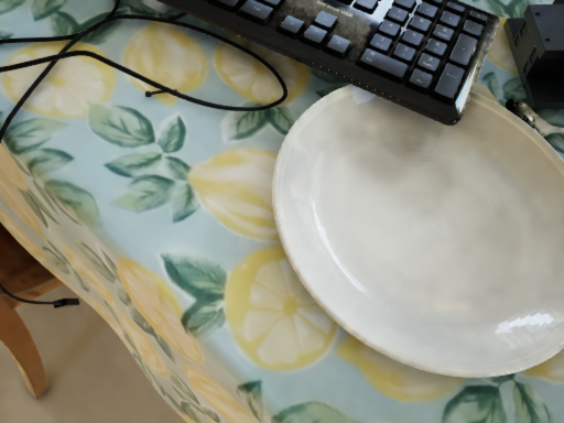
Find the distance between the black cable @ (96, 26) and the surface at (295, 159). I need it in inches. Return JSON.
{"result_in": 7.7}

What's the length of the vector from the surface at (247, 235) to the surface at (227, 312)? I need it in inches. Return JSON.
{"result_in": 2.1}

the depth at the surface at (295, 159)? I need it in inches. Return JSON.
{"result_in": 14.0}

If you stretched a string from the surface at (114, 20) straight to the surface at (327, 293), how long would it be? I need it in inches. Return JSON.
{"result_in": 10.9}

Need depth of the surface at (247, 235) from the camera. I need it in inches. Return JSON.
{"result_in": 13.8}

